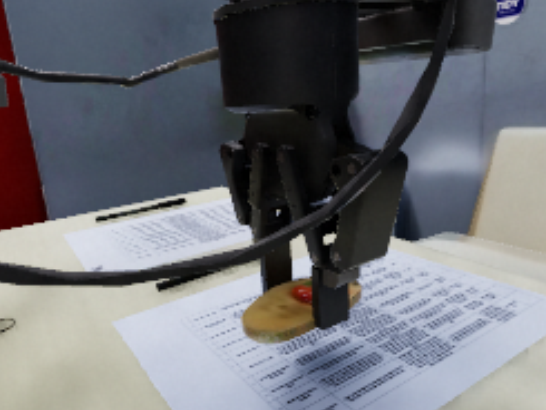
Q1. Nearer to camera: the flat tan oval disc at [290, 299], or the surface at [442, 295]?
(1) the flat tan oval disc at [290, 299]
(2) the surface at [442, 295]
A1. 1

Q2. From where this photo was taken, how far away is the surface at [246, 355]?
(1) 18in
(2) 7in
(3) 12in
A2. 3

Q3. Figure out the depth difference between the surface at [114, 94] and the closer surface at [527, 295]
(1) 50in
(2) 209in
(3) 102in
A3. 1

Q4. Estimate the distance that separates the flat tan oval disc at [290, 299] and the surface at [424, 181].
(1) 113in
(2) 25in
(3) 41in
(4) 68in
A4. 4

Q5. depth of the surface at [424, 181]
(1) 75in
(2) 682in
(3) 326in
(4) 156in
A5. 1

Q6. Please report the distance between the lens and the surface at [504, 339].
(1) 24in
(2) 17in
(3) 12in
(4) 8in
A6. 3

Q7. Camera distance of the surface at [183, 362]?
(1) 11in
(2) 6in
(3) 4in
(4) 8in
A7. 1

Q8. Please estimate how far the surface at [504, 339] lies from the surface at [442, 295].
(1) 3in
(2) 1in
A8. 1

